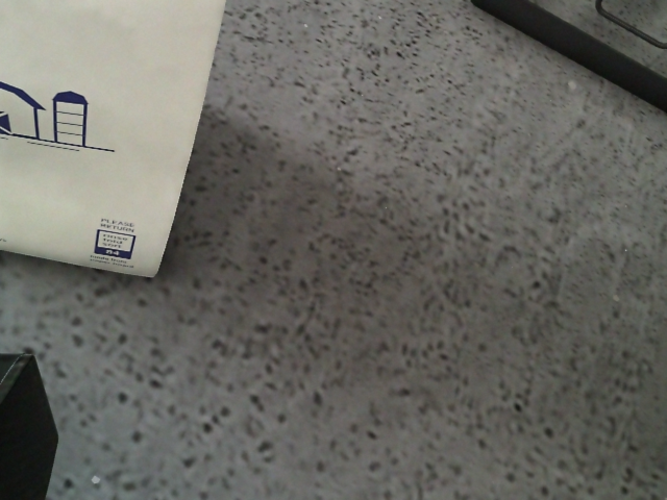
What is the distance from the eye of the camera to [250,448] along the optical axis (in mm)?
196

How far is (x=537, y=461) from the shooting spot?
0.225 metres

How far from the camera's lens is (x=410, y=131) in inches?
10.77

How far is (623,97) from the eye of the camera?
0.331m

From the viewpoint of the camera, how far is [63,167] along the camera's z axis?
160 mm

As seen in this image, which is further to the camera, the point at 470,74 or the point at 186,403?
the point at 470,74

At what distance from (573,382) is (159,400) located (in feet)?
0.449

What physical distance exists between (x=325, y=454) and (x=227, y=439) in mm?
28

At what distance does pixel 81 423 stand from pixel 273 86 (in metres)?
0.135

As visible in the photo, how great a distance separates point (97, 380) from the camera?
0.191 meters

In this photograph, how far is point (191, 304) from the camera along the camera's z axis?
21.0cm

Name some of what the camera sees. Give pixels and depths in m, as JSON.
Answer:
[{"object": "cup rack", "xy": [568, 40], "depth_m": 0.322}]

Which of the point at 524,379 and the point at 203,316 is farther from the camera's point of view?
the point at 524,379

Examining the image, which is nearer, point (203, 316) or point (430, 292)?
point (203, 316)

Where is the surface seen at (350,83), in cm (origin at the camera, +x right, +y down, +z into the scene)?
(0.7, -6.3, 27.5)

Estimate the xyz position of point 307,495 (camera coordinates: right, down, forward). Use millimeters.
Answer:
(-7, 66, 195)

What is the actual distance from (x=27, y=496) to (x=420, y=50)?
0.790 feet

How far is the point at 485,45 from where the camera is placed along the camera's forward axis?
0.314 meters
